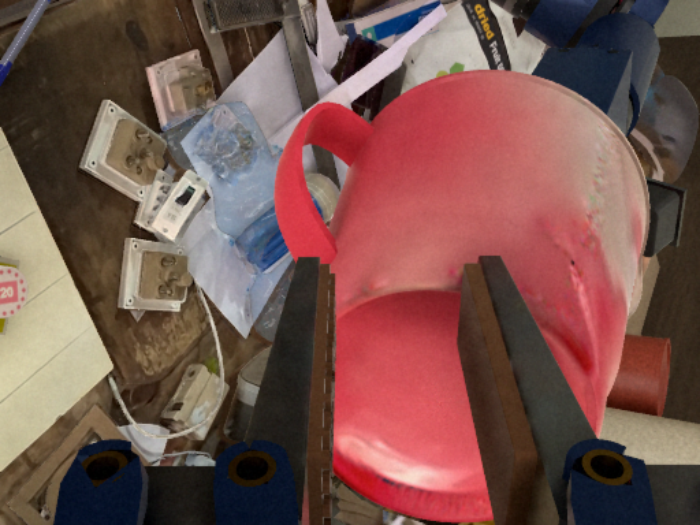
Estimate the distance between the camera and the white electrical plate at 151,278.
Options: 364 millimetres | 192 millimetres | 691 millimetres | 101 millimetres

691 millimetres

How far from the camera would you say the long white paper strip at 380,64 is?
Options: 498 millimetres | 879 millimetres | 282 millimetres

879 millimetres

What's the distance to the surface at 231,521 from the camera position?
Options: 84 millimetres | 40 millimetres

84 millimetres

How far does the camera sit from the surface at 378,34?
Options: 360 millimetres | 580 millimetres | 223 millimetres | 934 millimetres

934 millimetres

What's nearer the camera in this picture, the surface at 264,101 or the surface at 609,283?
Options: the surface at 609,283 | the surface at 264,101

the surface at 609,283

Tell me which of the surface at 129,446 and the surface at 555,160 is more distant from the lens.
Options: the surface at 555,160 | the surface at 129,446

the surface at 555,160

